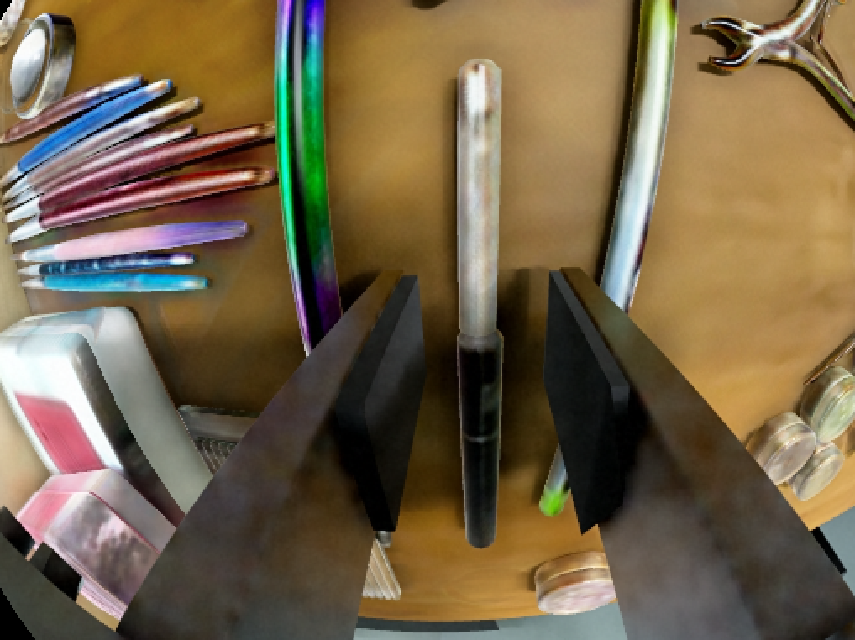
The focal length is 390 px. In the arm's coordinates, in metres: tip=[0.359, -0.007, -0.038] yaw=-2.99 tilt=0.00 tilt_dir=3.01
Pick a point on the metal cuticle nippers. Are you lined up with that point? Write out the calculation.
Metal cuticle nippers: at (765, 44)
Going straight down, the gripper lands at: (482, 313)
Error right in the image: about 0.069 m
Error up in the image: about 0.068 m
Image right, in the arm's axes = (cos(yaw), sin(yaw)) = (cos(-2.99), sin(-2.99)) = (-0.989, -0.151)
Image up, in the arm's axes = (-sin(yaw), cos(yaw)) = (0.151, -0.989)
Move = error right * image right + error up * image up = 0.069 * (-0.989, -0.151) + 0.068 * (0.151, -0.989) = (-0.058, -0.078) m
Goal = tip + move = (0.359, -0.007) + (-0.058, -0.078) = (0.301, -0.085) m
Length of the move = sqrt((-0.058)^2 + (-0.078)^2) = 0.097 m
Lined up (within 0.02 m)? 0.097 >= 0.02, so no
